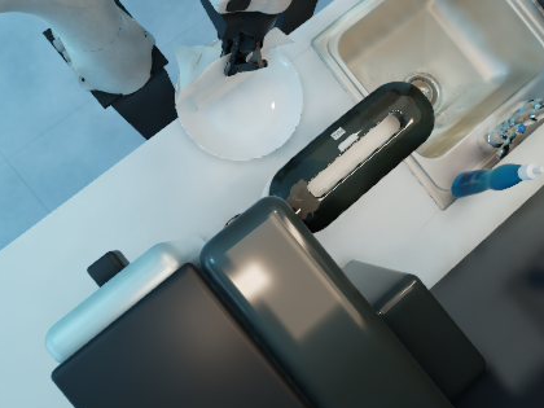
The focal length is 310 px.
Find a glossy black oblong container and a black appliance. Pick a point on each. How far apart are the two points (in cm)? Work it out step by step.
Glossy black oblong container: at (314, 162), depth ≈ 47.9 cm
Black appliance: at (306, 284), depth ≈ 34.3 cm
Offset in the image plane ≈ 15.5 cm
Depth offset = 47.9 - 34.3 = 13.6 cm
Total distance = sqrt(offset in the image plane^2 + depth offset^2) = sqrt(15.5^2 + 13.6^2) = 20.6 cm
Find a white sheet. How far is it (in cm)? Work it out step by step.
Location: (198, 83)
Edges: (214, 45), (215, 100)
Span in the image = sqrt((215 - 214)^2 + (100 - 45)^2) = 55 px
Physical span ≈ 10.4 cm
Depth = focal length * physical span / span in the image = 310 * 10.4 / 55 = 58.6 cm
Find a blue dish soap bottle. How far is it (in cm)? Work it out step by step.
Location: (491, 179)
Edges: (451, 187), (518, 173)
Span in the image = sqrt((518 - 451)^2 + (187 - 173)^2) = 68 px
Physical span ≈ 13.7 cm
Depth = focal length * physical span / span in the image = 310 * 13.7 / 68 = 62.5 cm
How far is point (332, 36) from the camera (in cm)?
69.0
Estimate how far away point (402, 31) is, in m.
0.85
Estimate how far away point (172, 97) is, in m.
0.81
